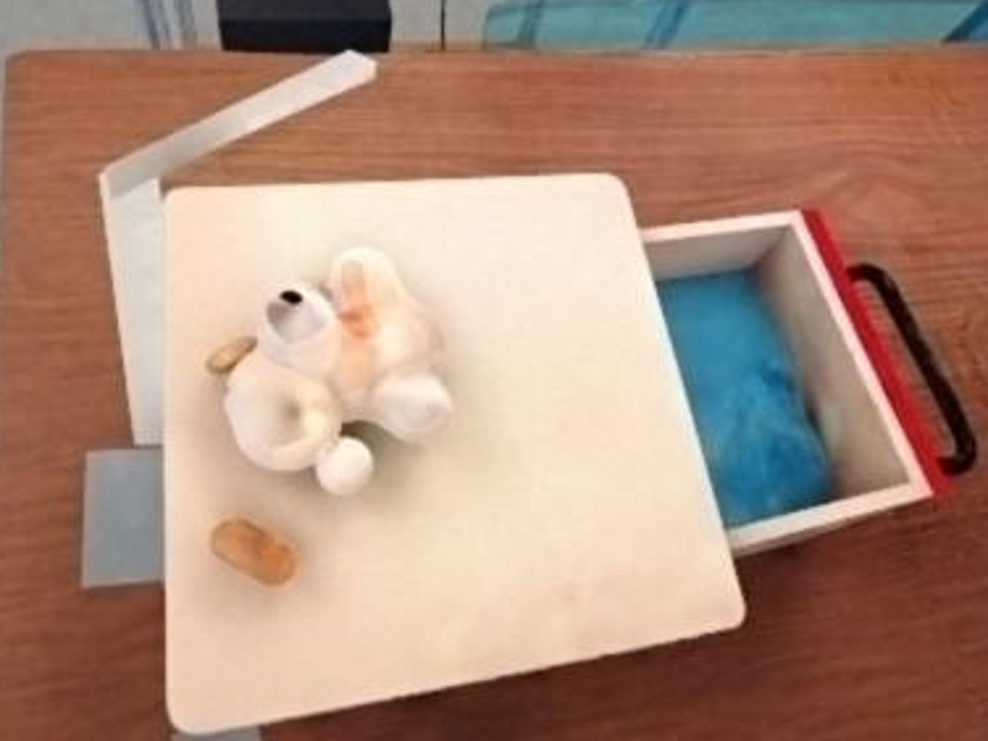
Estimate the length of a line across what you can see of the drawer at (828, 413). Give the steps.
Physical size ≈ 11.7 cm
Edge pixels: (772, 213), (860, 522)
Size in pixels = √((860 − 772)² + (522 − 213)²) = 321 px
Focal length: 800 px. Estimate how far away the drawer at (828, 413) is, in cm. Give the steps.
Distance from the camera = focal length × physical size ÷ size in pixels = 800 × 11.7 ÷ 321 = 29.2 cm
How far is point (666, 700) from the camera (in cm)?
30.3
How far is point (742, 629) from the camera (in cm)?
32.1
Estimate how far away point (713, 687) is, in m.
0.309
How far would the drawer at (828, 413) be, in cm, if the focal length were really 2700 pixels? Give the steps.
Distance from the camera = focal length × physical size ÷ size in pixels = 2700 × 11.7 ÷ 321 = 98.4 cm
